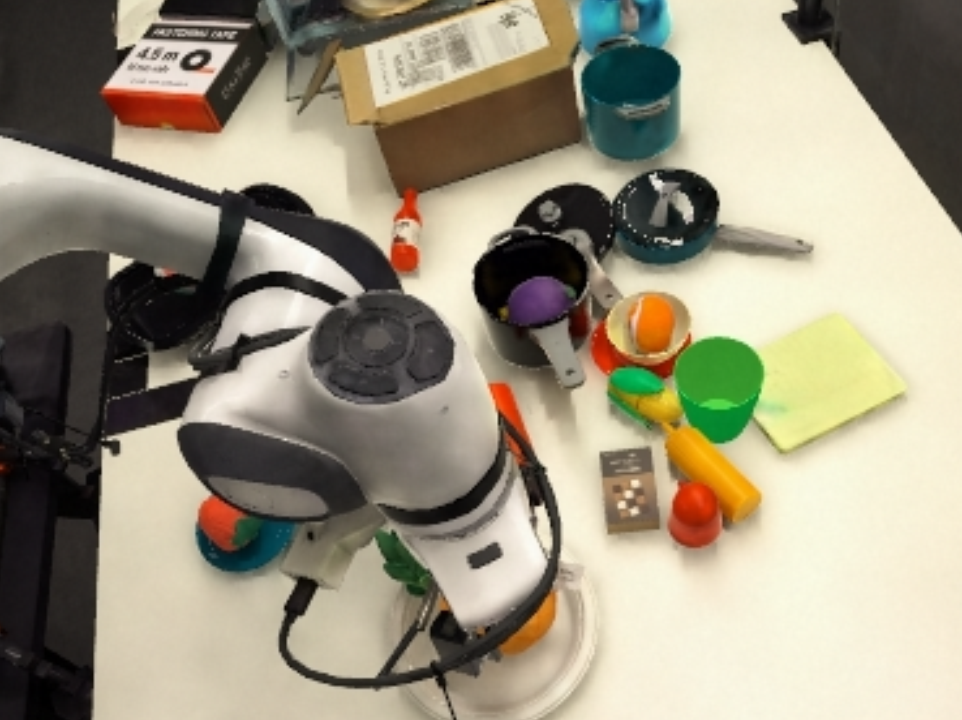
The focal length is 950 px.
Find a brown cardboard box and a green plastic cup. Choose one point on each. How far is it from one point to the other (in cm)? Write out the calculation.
Brown cardboard box: at (454, 121), depth ~ 106.2 cm
Green plastic cup: at (705, 369), depth ~ 87.5 cm
Difference in the image plane ~ 37.0 cm
Depth difference = 106.2 - 87.5 = 18.7 cm
Straight-line distance = sqrt(difference in the image plane**2 + depth difference**2) = sqrt(37.0**2 + 18.7**2) = 41.5 cm
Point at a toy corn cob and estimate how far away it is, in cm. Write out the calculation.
Position in the image: (624, 387)
Edges: (612, 370), (671, 422)
Apparent size = sqrt((671 - 612)**2 + (422 - 370)**2) = 79 px
Actual size ~ 7.3 cm
Distance = focal length * actual size / apparent size = 950 * 7.3 / 79 = 87.8 cm
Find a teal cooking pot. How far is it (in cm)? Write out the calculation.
Position in the image: (650, 108)
Edges: (630, 37), (630, 161)
Apparent size = 161 - 37 = 124 px
Actual size ~ 14.6 cm
Distance = focal length * actual size / apparent size = 950 * 14.6 / 124 = 111.9 cm
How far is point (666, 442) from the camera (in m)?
0.860
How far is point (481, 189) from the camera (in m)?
1.121
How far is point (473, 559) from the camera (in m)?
0.553
